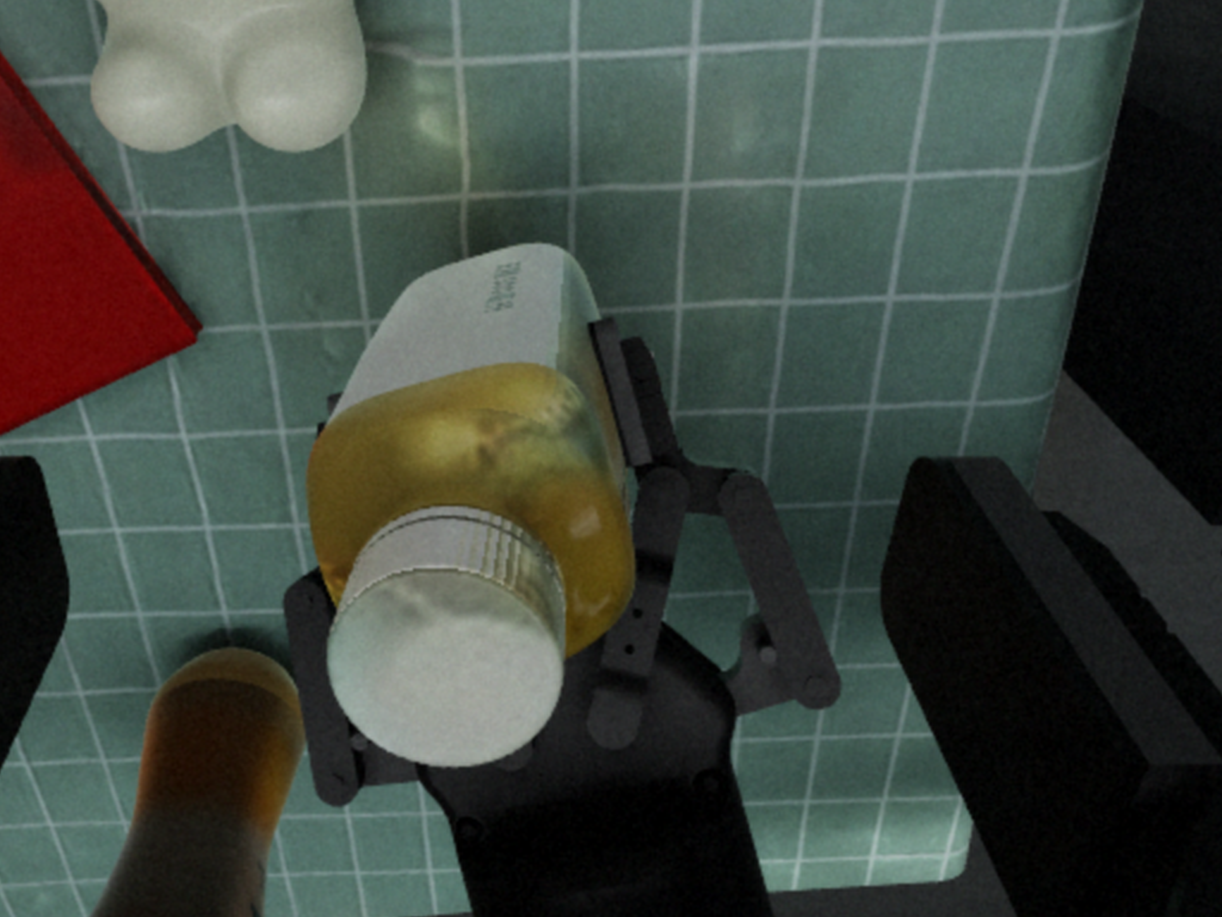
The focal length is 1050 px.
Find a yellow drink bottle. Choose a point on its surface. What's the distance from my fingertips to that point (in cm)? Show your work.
Where the fingertips would meet: pixel (474, 491), depth ≈ 11.2 cm
Yellow drink bottle: pixel (485, 409), depth ≈ 20.6 cm
Forward = object depth - fingertip depth = 20.6 - 11.2 = 9.4 cm
Right of the fingertips ≈ 0.3 cm
Down from the fingertips ≈ -0.3 cm
Total distance = √(forward² + right² + down²) = √(9.4² + 0.3² + (-0.3)²) = 9.4 cm
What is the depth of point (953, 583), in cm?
9.4
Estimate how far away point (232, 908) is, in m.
0.368
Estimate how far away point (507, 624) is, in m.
0.175
